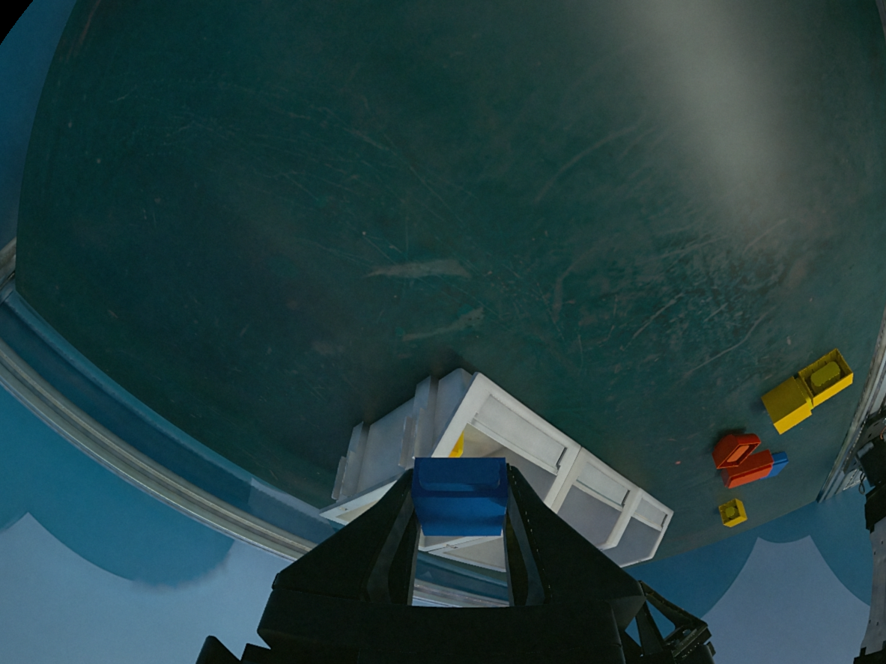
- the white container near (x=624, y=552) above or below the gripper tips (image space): below
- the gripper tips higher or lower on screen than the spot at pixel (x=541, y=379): lower
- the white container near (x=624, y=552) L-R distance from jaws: right 19.8 cm
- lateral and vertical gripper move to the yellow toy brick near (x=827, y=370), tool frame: right 32.7 cm and down 1.0 cm
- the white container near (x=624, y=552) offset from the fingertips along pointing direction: 17.3 cm
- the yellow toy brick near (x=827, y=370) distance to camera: 25.0 cm
